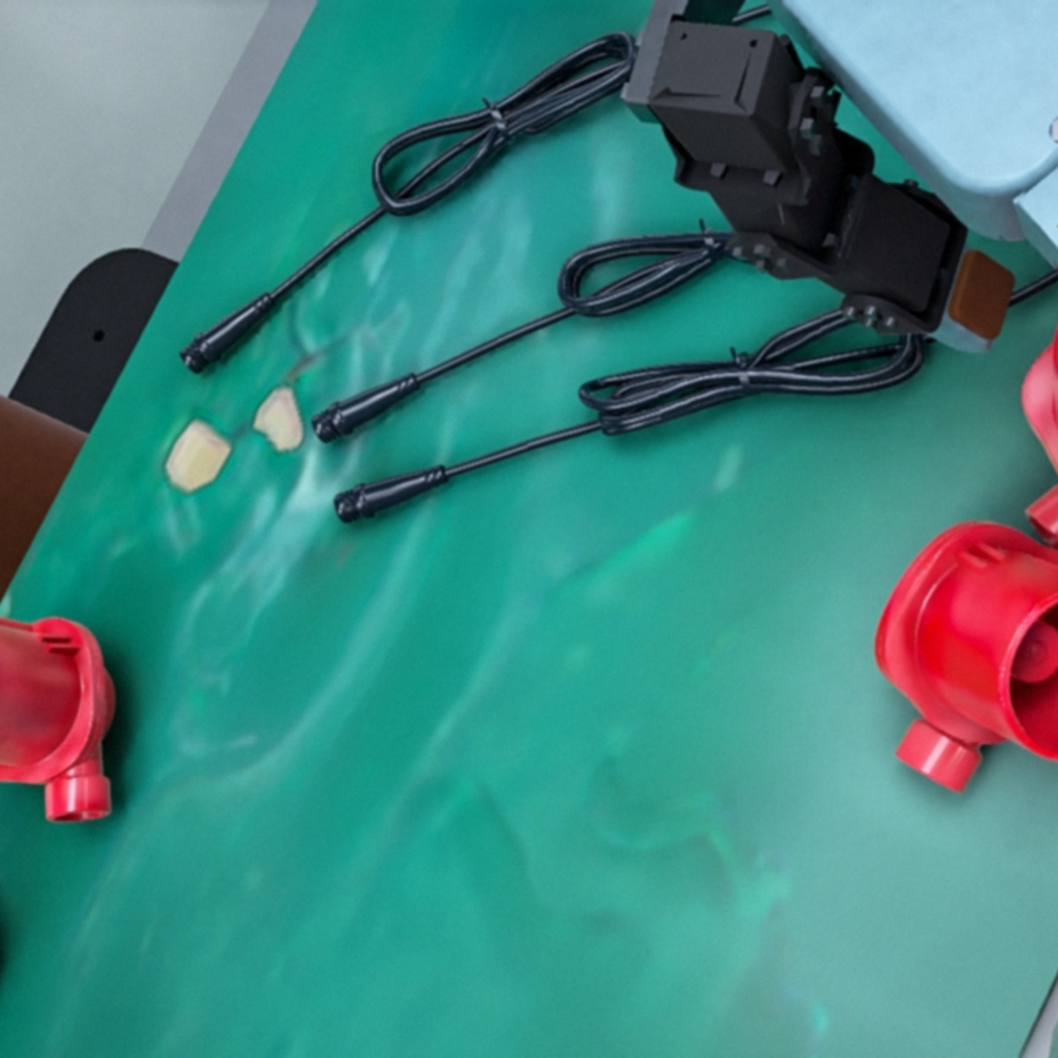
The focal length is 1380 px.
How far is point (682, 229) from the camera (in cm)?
46.4
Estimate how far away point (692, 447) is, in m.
0.443
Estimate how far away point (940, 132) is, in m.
0.256
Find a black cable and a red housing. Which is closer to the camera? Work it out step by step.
Black cable: pixel (535, 95), depth ≈ 49.2 cm
Red housing: pixel (1035, 635), depth ≈ 34.7 cm
Compare the depths: 34.7 < 49.2
Closer: red housing
